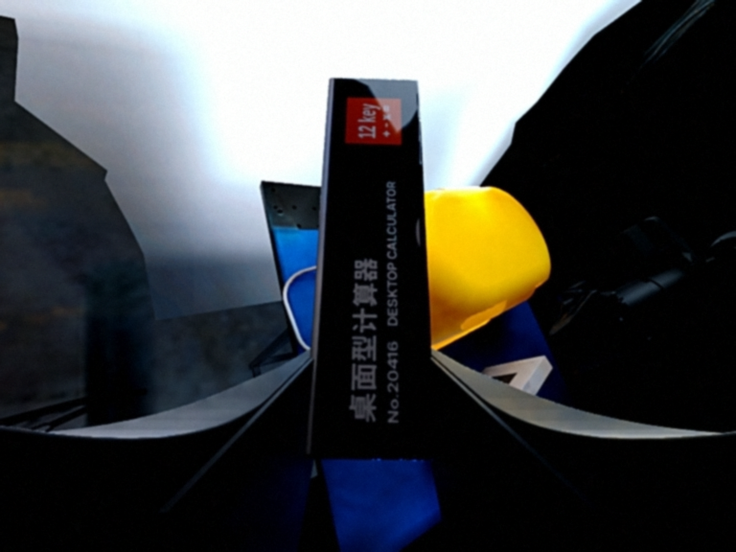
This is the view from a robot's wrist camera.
Input: I'm curious how long the calculator box seen at x=355, y=246 is. (Unit: mm)
Output: I'd guess 133mm.
Input: For a 20mm opening, is the calculator box seen at x=355, y=246 narrow enough? Return a boolean.
Output: False
Input: Estimate the distance from the camera to the calculator box seen at x=355, y=246. (Unit: mm)
Output: Somewhere near 100mm.
